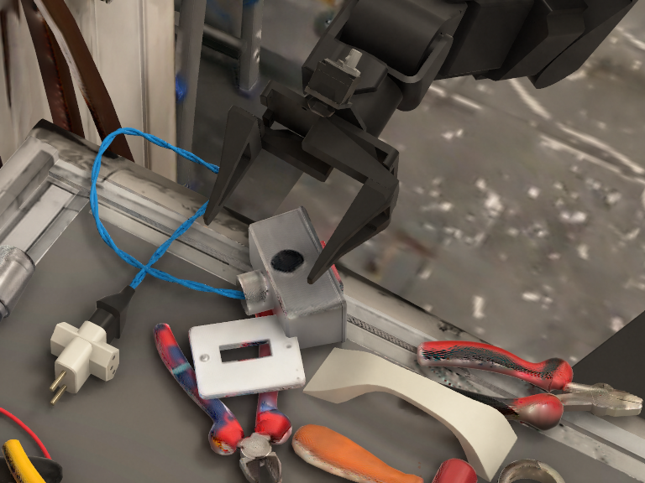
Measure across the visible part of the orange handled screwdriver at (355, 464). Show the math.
True size: about 2.4 cm
Endpoints: (348, 479), (363, 448)
Size in the image = sqrt((363 - 348)^2 + (479 - 448)^2) = 34 px
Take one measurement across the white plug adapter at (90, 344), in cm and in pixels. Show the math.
True size: about 4.9 cm
Endpoints: (51, 336), (119, 351)
Size in the image = sqrt((119 - 51)^2 + (351 - 336)^2) = 70 px
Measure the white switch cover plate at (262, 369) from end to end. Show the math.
True size: about 7.6 cm
Endpoints: (194, 365), (299, 349)
Size in the image = sqrt((299 - 194)^2 + (365 - 349)^2) = 106 px
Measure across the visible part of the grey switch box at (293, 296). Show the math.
True size: about 9.9 cm
Endpoints: (265, 219), (311, 346)
Size in the image = sqrt((311 - 265)^2 + (346 - 219)^2) = 135 px
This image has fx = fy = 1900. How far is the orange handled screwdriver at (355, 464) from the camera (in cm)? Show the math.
Depth = focal length * true size / size in the image = 1900 * 2.4 / 34 = 134.1 cm
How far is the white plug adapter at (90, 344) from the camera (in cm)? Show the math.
Depth = focal length * true size / size in the image = 1900 * 4.9 / 70 = 133.0 cm
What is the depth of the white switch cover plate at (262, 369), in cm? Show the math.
Depth = focal length * true size / size in the image = 1900 * 7.6 / 106 = 136.2 cm
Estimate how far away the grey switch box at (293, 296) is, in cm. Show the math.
Depth = focal length * true size / size in the image = 1900 * 9.9 / 135 = 139.3 cm
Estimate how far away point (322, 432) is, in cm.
131.1
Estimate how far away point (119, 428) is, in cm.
133.0
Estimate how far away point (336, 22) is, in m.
1.30
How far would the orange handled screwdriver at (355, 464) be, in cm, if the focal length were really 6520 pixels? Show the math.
Depth = focal length * true size / size in the image = 6520 * 2.4 / 34 = 460.2 cm
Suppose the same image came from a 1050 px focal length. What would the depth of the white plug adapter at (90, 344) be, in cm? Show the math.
Depth = focal length * true size / size in the image = 1050 * 4.9 / 70 = 73.5 cm
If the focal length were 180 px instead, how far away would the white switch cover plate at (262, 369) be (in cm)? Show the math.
Depth = focal length * true size / size in the image = 180 * 7.6 / 106 = 12.9 cm
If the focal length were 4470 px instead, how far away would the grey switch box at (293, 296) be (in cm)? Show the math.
Depth = focal length * true size / size in the image = 4470 * 9.9 / 135 = 327.8 cm
